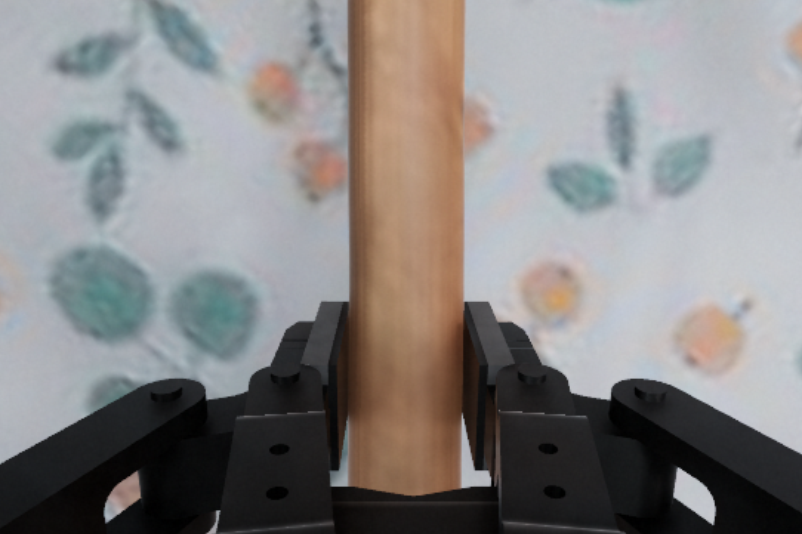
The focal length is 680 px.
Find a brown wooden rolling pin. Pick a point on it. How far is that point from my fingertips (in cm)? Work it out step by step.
Where the fingertips would meet: at (405, 352), depth ≈ 15.4 cm
Brown wooden rolling pin: at (426, 361), depth ≈ 13.8 cm
Ahead = object depth - fingertip depth = 13.8 - 15.4 = -1.6 cm
Right of the fingertips ≈ 0.4 cm
Down from the fingertips ≈ 0.0 cm
Straight-line distance = sqrt(ahead^2 + right^2 + down^2) = sqrt((-1.6)^2 + 0.4^2 + 0.0^2) = 1.6 cm
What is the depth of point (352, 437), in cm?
14.5
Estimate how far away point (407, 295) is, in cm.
13.7
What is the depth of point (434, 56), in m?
0.136
